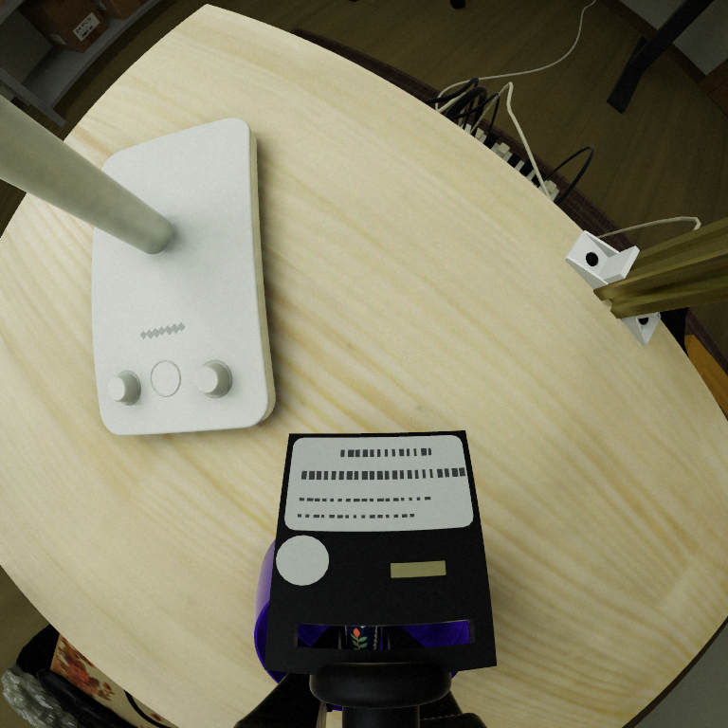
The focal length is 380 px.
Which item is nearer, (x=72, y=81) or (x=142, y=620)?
(x=142, y=620)

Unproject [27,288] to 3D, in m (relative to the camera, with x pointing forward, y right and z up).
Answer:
(0.148, -0.190, 0.042)

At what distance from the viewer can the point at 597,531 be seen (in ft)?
0.493

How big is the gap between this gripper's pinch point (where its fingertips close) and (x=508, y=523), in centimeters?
7.2

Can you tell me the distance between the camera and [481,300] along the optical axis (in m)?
0.150

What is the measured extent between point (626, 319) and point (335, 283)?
0.136 meters

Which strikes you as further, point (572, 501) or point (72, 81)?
point (72, 81)

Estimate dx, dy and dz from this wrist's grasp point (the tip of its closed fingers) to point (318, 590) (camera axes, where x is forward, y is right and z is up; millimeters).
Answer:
(-70, -14, 66)

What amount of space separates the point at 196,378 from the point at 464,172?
0.141 meters

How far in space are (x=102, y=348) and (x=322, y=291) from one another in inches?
3.91

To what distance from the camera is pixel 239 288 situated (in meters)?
0.135

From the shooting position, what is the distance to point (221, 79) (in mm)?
148

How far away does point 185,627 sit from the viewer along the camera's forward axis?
14.9 cm

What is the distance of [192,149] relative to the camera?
13.4 centimetres

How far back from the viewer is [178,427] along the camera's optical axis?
5.30 inches

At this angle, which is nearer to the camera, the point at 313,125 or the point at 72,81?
the point at 313,125

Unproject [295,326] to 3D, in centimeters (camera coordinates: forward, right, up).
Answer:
(14.9, -2.8, 1.5)

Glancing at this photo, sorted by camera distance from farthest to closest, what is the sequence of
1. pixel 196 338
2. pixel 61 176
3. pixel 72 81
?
pixel 72 81, pixel 196 338, pixel 61 176

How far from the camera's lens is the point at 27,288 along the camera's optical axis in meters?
0.148

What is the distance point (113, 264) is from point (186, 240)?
0.124 feet

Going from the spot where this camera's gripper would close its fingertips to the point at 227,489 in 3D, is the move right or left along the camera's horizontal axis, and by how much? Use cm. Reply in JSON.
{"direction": "left", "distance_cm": 6.6}

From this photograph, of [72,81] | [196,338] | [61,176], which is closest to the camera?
[61,176]

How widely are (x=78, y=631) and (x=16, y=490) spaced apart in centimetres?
10.1

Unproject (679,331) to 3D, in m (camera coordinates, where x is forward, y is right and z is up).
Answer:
(0.173, 0.194, 0.020)

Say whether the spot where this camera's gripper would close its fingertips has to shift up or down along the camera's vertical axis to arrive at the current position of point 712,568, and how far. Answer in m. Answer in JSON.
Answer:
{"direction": "down", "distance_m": 0.040}

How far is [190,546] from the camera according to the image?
149 mm

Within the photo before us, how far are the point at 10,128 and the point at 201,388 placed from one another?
0.342ft
